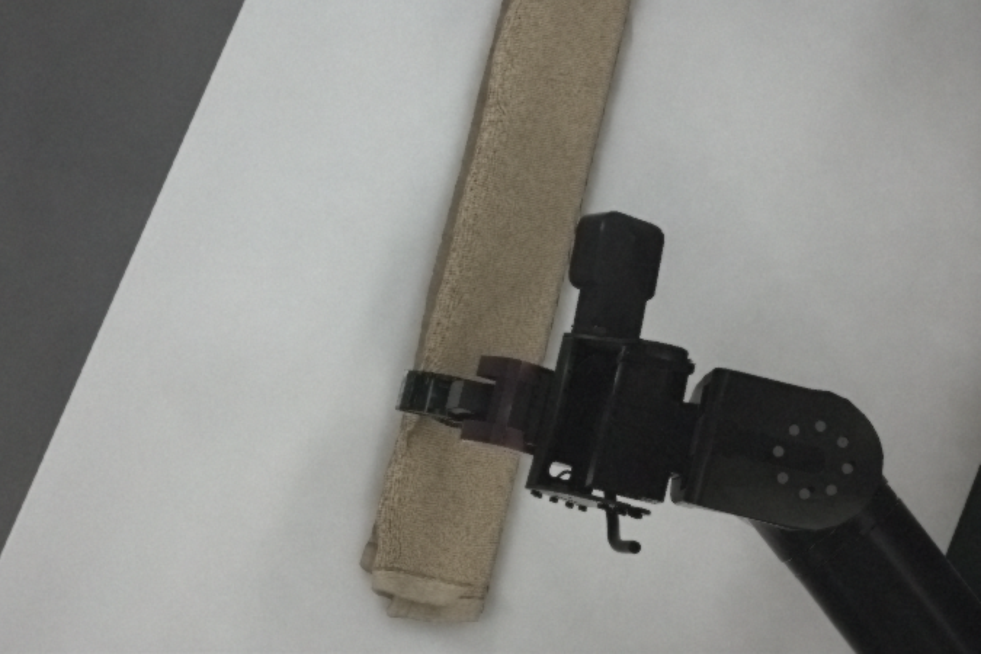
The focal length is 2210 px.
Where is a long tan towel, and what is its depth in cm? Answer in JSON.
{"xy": [544, 69], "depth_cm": 155.1}
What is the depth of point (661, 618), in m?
1.510
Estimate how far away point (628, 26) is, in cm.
157.7
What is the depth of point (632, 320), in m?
1.331
